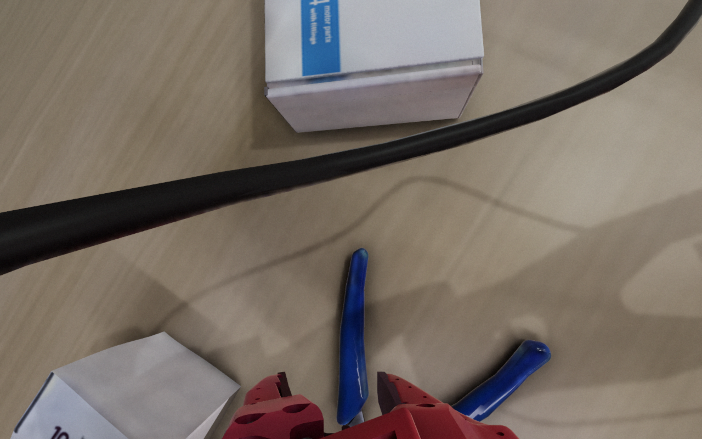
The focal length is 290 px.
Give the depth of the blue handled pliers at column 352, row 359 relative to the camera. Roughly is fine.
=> I'd say 15 cm.
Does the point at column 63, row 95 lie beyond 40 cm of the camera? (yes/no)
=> No
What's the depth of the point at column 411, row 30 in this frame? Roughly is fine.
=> It's about 12 cm away.
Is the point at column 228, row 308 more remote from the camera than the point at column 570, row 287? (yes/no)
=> Yes
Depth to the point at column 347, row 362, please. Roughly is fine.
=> 15 cm, roughly.
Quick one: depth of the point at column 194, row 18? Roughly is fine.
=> 19 cm.
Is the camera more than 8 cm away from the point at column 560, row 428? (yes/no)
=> Yes
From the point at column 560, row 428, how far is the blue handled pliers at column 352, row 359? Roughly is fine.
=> Around 11 cm.
